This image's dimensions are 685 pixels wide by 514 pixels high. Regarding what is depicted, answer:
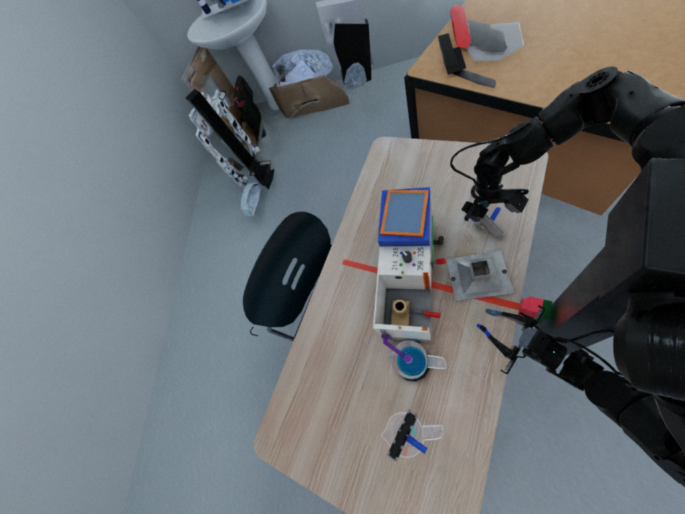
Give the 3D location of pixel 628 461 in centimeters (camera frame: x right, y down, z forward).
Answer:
(111.3, 79.5, 116.4)

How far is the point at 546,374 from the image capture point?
1.348m

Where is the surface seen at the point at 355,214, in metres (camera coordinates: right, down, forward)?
(0.048, -0.156, 1.101)

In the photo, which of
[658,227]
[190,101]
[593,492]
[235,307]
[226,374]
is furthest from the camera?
[235,307]

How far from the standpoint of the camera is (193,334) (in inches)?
78.09

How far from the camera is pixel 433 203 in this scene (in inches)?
40.35

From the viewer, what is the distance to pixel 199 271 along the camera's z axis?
2.184m

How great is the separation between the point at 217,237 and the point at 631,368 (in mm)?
2327

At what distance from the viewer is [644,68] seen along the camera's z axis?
99.5cm

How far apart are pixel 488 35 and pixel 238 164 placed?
172.2 centimetres

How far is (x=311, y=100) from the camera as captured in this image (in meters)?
2.389

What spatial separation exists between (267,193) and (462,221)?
1687mm

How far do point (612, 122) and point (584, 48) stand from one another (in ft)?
2.978

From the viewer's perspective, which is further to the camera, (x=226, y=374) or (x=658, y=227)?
(x=226, y=374)

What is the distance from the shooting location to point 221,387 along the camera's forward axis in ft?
5.836

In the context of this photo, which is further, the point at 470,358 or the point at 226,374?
the point at 226,374

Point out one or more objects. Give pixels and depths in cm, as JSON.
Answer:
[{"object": "chimney", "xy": [484, 282], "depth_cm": 85.8}, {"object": "clean burner", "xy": [488, 221], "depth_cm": 88.0}, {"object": "spectrometer", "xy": [408, 260], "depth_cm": 76.8}, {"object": "sooty burner", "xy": [409, 422], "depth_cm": 69.5}, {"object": "orange-framed panel", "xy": [395, 221], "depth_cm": 80.7}]

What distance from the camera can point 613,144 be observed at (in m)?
1.070
